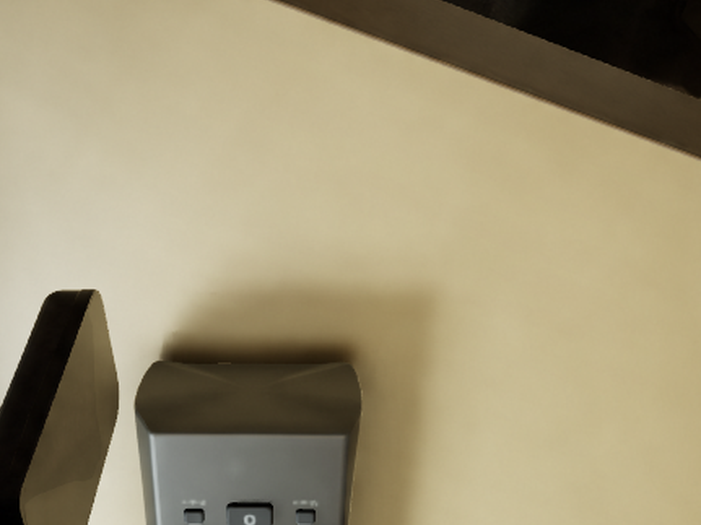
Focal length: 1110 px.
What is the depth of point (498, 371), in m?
0.270
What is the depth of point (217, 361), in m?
0.266
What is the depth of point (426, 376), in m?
0.270
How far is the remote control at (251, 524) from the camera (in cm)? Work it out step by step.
Physical size ≈ 4.8 cm
Edge pixels: (144, 524), (349, 524)
Size in pixels = 349 − 144 = 205 px
Distance from the camera = focal length × physical size / size in pixels = 1110 × 4.8 / 205 = 26.0 cm
